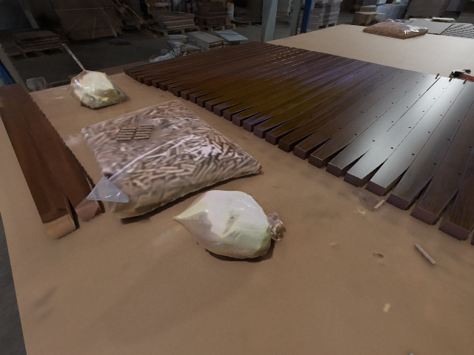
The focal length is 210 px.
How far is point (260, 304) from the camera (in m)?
0.26
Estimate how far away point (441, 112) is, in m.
0.59
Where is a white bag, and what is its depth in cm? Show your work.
Pixel: (224, 225)
Endpoints: (194, 200), (268, 248)
Apparent size = sqrt((268 - 194)^2 + (248 - 200)^2) = 88 px
True size ≈ 11.6 cm
Distance = focal length * true size / apparent size = 210 * 11.6 / 88 = 27.7 cm
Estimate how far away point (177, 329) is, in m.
0.24
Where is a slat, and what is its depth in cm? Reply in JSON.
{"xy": [420, 108], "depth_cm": 61.2}
